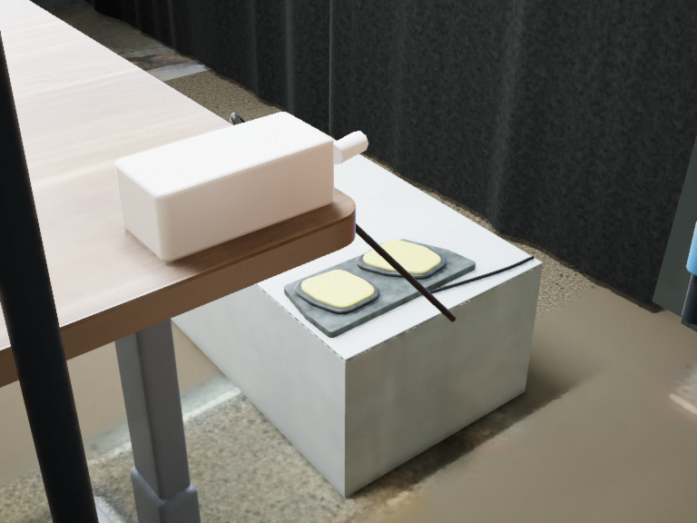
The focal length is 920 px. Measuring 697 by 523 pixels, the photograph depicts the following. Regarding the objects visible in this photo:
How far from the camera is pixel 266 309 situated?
1.57 metres

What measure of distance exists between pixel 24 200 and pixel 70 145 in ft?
1.26

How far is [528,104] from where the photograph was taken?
6.755ft

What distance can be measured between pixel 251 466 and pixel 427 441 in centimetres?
31.2

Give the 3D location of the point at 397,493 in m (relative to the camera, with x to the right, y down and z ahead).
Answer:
(0.082, 0.393, 1.566)

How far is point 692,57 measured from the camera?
172.1cm

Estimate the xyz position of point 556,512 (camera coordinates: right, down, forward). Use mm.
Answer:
(346, 417, 1533)

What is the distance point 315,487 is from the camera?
1.58m

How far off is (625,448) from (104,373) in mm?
1002

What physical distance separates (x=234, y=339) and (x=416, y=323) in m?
0.41

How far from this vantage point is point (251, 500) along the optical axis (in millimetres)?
1551

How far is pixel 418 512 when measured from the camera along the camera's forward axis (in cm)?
153.1

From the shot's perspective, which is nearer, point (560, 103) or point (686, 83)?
point (686, 83)

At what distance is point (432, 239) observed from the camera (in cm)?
169.5

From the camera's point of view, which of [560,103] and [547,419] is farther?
[560,103]

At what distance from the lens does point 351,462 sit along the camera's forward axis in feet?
5.00

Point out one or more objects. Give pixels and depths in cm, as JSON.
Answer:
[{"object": "white power box", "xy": [188, 182], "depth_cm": 57.1}]

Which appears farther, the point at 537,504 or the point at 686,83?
the point at 686,83
